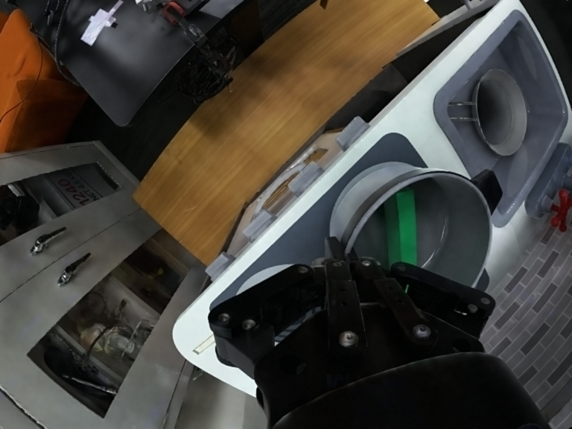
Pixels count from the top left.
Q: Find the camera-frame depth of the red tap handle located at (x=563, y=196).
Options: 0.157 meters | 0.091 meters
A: 0.157 meters
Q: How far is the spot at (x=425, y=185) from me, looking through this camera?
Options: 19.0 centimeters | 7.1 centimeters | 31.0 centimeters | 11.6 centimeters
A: 19.0 centimeters
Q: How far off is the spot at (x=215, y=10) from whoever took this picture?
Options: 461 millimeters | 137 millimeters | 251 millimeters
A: 251 millimeters
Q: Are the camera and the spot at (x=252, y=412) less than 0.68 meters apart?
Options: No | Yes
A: Yes
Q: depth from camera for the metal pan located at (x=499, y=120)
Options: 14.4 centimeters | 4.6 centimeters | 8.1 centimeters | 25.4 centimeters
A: 25.4 centimeters
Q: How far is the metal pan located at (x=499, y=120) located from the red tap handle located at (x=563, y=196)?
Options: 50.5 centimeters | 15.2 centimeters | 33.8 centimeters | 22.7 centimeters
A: 15.2 centimeters
